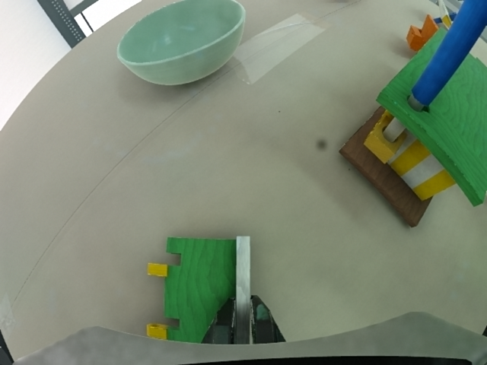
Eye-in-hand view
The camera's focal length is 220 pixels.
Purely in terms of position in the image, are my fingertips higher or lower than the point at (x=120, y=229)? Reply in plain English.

In the image, the fingertips appear lower than the point at (x=120, y=229).

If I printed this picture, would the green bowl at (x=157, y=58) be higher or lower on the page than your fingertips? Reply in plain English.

In the picture, the green bowl at (x=157, y=58) appears higher than the fingertips.

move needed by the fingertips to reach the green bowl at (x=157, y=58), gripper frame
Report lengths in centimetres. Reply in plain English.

The green bowl at (x=157, y=58) is 10.0 cm left, 16.9 cm up and 16.2 cm forward.

